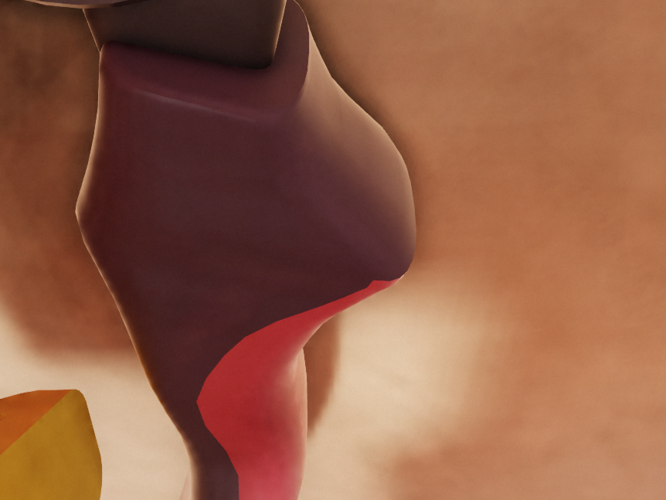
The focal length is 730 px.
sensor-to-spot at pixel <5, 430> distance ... 6.5 centimetres
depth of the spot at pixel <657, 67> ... 6.5 centimetres
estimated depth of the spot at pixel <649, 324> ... 9.1 centimetres
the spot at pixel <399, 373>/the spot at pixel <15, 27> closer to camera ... the spot at pixel <15, 27>
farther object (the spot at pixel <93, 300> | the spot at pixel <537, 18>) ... the spot at pixel <93, 300>
